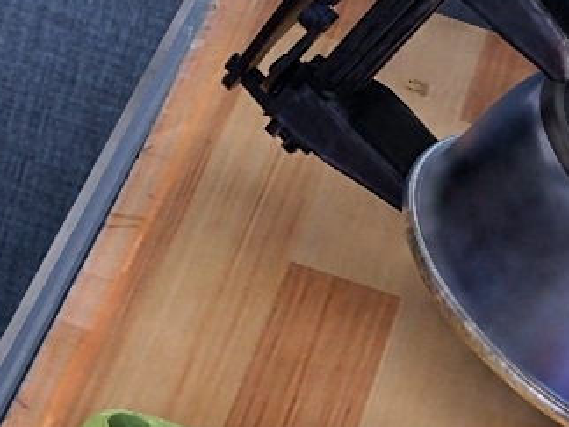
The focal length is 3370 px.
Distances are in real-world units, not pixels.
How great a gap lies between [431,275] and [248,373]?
0.052 m

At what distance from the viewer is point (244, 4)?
3.332ft

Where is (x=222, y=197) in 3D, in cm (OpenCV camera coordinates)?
(-1.7, -0.4, 91.2)

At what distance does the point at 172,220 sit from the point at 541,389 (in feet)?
0.400

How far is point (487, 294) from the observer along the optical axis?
0.834 metres

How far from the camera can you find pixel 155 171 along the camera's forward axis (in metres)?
0.915

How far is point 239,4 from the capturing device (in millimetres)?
1015

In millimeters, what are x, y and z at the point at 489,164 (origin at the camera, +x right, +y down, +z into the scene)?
(51, -12, 843)

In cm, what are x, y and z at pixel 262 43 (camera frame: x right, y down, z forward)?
(-0.6, -4.5, 88.6)

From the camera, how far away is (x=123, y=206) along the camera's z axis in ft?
2.936

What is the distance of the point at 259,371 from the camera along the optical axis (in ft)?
2.766

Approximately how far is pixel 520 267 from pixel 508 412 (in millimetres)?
47

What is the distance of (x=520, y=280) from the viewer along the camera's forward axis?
828 mm

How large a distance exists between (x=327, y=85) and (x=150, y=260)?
6.6cm

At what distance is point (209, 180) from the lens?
3.014 ft

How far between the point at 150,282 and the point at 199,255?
22mm

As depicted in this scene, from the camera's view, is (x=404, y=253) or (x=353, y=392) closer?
(x=353, y=392)

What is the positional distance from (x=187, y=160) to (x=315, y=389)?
4.18 inches

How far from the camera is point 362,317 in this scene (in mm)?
878
